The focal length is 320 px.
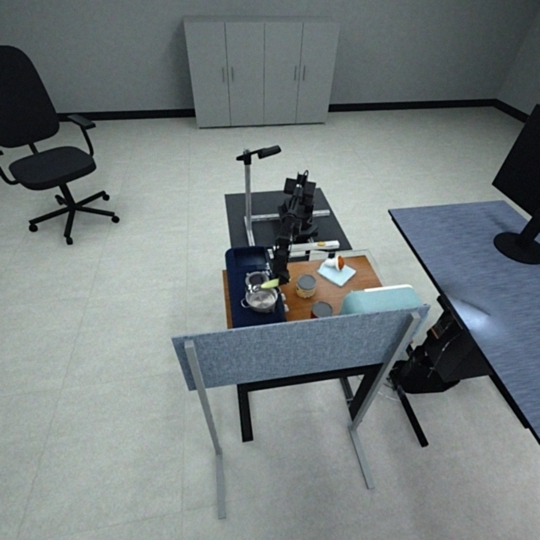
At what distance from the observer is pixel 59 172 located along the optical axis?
2.173 meters

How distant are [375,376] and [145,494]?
1.033 m

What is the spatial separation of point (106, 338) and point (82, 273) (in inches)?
23.82

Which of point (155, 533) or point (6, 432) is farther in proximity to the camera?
point (6, 432)

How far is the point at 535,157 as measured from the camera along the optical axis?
4.160 ft

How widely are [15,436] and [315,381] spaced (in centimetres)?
137.0

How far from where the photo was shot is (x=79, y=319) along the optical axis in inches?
75.08

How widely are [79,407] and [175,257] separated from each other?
3.589 ft

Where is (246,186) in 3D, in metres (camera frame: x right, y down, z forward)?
(-0.093, -0.333, 1.293)

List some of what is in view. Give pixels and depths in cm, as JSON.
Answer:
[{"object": "silver metal pot", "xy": [260, 305], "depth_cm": 104.9}, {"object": "light blue folded cloth", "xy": [335, 275], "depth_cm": 121.8}]

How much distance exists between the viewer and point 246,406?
121.7cm

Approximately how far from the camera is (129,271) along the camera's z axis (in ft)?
7.217

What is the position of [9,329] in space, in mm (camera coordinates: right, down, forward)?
(-1485, 338, 1849)

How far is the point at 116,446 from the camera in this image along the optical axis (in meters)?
1.431

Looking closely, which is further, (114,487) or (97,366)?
(97,366)

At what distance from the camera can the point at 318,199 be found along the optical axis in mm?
1677

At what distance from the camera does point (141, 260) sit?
2.280 metres

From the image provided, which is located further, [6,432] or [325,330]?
[6,432]
